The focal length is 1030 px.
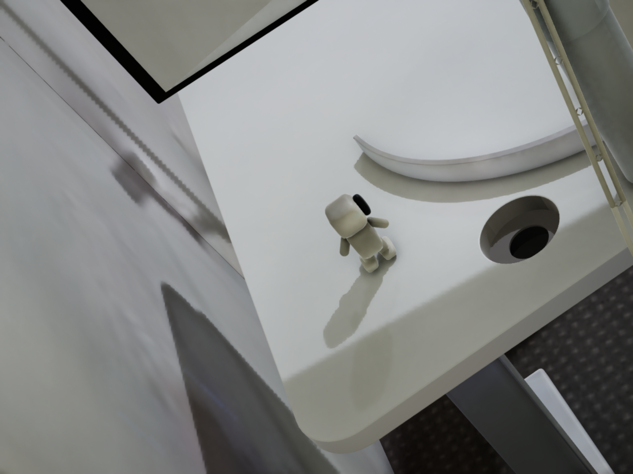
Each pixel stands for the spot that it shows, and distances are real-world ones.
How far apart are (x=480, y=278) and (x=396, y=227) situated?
0.372 feet

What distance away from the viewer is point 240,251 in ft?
3.170

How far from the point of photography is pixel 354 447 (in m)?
0.755

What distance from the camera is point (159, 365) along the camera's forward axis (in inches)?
47.28

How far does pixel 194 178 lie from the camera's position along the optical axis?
202.1 centimetres

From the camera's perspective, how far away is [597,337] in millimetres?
1840

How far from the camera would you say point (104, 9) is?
744 millimetres

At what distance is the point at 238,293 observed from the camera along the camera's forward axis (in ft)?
5.710

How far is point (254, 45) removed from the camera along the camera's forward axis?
3.975ft

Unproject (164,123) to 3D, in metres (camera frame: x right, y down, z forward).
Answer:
(-0.312, -0.234, 2.109)

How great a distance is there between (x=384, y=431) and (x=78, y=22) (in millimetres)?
1474

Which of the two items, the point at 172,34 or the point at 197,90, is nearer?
the point at 172,34

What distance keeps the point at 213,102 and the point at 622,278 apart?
1.011 meters

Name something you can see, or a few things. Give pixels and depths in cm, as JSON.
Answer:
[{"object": "desk toy", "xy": [346, 217], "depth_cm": 80.0}]

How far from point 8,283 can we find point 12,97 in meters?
0.449

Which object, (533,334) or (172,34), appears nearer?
(172,34)

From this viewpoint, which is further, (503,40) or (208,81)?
(208,81)

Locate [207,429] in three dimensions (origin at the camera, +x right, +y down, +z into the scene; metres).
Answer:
(-0.127, 0.226, 1.201)
